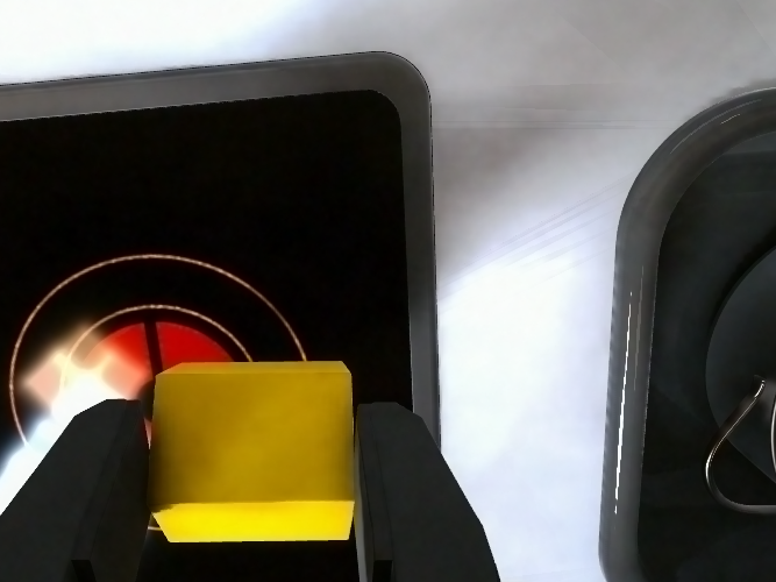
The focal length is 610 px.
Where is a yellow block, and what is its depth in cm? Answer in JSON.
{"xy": [241, 458], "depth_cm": 11.8}
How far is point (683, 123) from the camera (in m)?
0.166
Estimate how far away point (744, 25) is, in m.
0.159
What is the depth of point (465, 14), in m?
0.159
